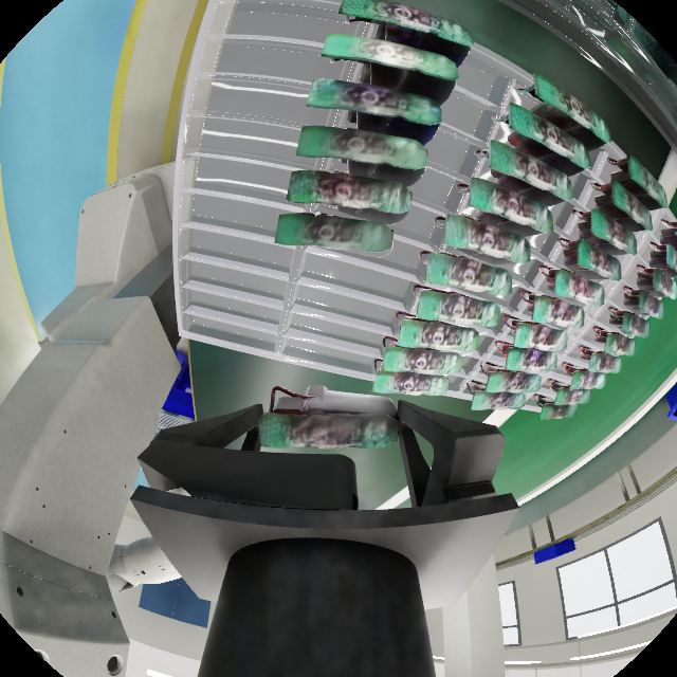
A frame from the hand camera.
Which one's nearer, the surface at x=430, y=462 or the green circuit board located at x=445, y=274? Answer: The green circuit board located at x=445, y=274 is nearer the lens.
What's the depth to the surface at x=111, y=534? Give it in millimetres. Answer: 257 mm from the camera.
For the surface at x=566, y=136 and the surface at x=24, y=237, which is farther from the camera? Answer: The surface at x=24, y=237 is further away.
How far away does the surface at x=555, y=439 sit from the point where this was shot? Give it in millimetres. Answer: That's 455 mm.
